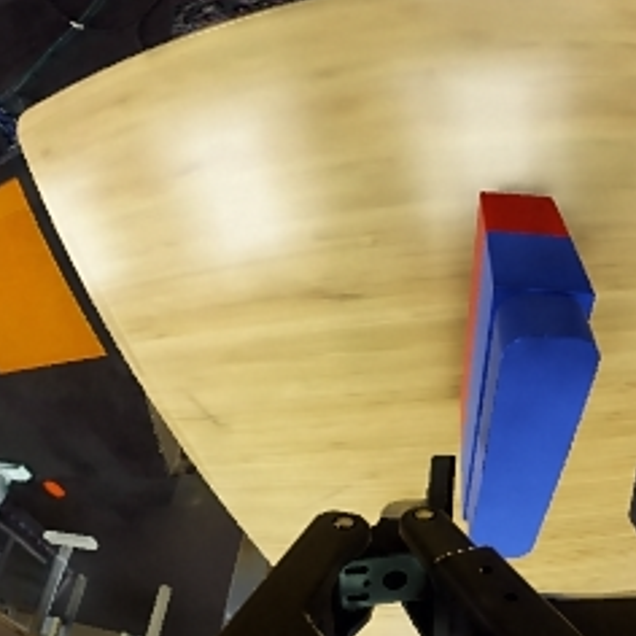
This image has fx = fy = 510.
Need the closer of the spot at pixel x=117, y=106 and the blue block at x=524, y=467 to the camera.
Answer: The blue block at x=524, y=467.
Need the closer of the spot at pixel x=626, y=160 and the spot at pixel x=243, y=260 to the camera.
Answer: The spot at pixel x=626, y=160.
Need the closer of the spot at pixel x=362, y=233 and the spot at pixel x=138, y=365 to the camera.
Answer: The spot at pixel x=362, y=233.
Need the closer of the spot at pixel x=357, y=389 and the spot at pixel x=456, y=322 to the camera.
Answer: The spot at pixel x=456, y=322.
The spot at pixel x=456, y=322 from the blue block at x=524, y=467, distance? Use centimeters.
Answer: 9.9 cm.
